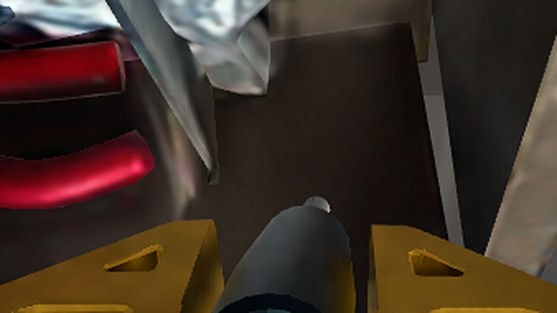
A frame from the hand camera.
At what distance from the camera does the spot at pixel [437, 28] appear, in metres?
0.281 metres

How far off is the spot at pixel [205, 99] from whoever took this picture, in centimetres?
27.8 centimetres

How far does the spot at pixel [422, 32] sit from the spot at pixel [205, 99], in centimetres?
9.0 centimetres

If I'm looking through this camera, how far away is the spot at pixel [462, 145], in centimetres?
24.0 centimetres

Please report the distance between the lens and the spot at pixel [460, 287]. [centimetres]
7.2 centimetres

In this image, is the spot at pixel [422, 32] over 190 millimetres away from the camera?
yes

